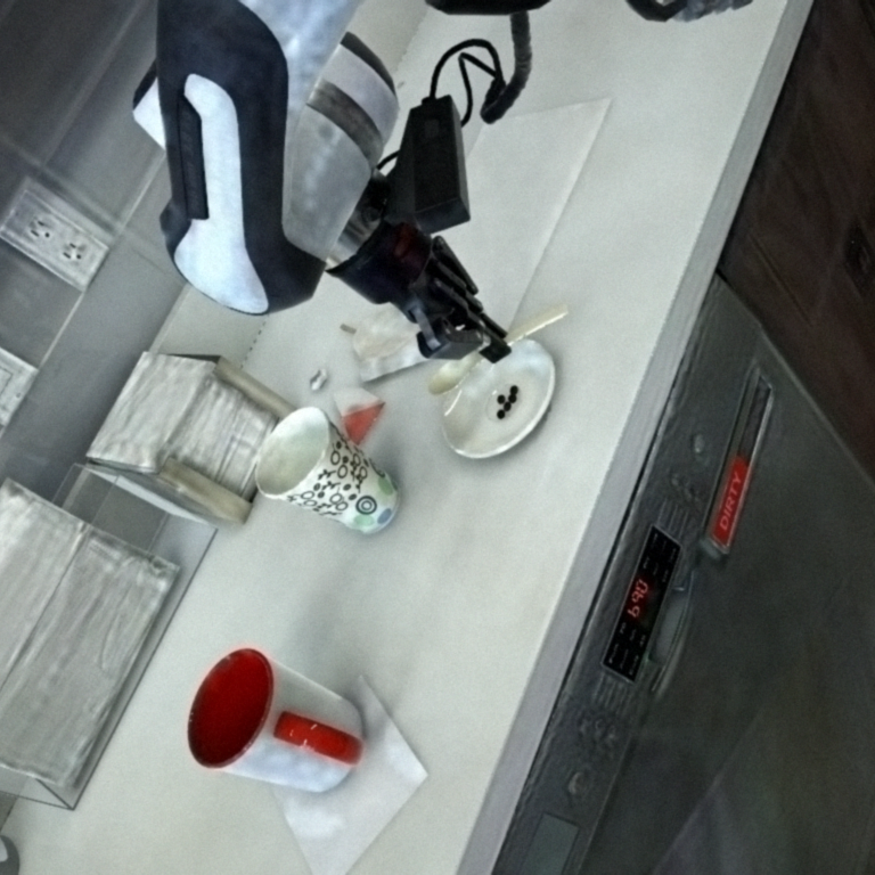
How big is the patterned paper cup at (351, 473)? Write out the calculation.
Physical size ≈ 12.9 cm
Edges: (265, 441), (399, 492)
Apparent size = √((399 − 265)² + (492 − 441)²) = 143 px
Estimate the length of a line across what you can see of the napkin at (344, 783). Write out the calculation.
Physical size ≈ 12.2 cm
Edges: (297, 841), (394, 724)
Apparent size = √((394 − 297)² + (841 − 724)²) = 152 px
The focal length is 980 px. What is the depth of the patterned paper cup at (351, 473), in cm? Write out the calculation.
Depth = focal length × physical size ÷ apparent size = 980 × 12.9 ÷ 143 = 88.4 cm
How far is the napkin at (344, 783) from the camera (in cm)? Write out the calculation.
Depth = focal length × physical size ÷ apparent size = 980 × 12.2 ÷ 152 = 78.7 cm
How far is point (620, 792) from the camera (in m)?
0.80
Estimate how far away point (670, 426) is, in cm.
82.5
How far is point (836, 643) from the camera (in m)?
1.10
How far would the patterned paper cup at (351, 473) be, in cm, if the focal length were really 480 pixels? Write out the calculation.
Depth = focal length × physical size ÷ apparent size = 480 × 12.9 ÷ 143 = 43.3 cm
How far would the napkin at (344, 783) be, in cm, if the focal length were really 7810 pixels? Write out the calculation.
Depth = focal length × physical size ÷ apparent size = 7810 × 12.2 ÷ 152 = 626.9 cm
